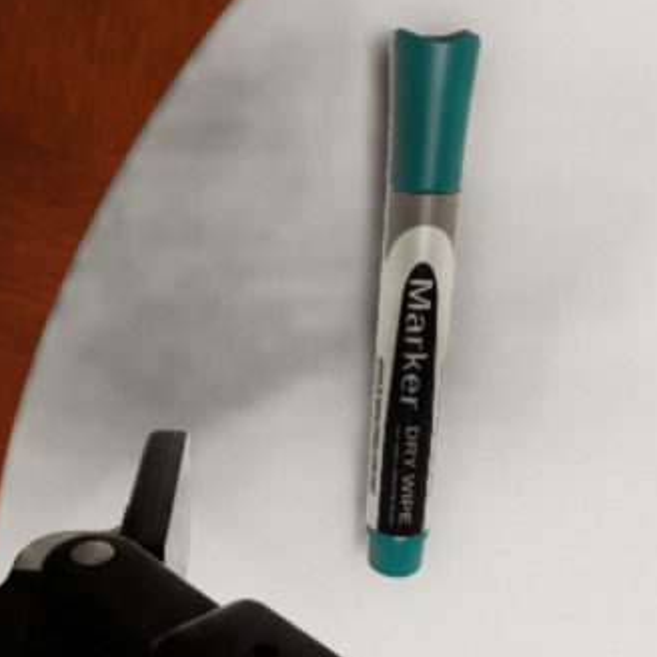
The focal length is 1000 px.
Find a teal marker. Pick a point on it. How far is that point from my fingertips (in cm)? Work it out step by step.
Where the fingertips would meet: at (446, 448), depth ≈ 17.3 cm
Teal marker: at (415, 85), depth ≈ 20.4 cm
Ahead = object depth - fingertip depth = 20.4 - 17.3 = 3.1 cm
Right of the fingertips ≈ -0.1 cm
Down from the fingertips ≈ -7.2 cm
Total distance = √(ahead² + right² + down²) = √(3.1² + (-0.1)² + (-7.2)²) = 7.8 cm
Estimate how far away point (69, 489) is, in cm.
25.8
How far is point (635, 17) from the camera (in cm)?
21.6
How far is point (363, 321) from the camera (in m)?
0.241
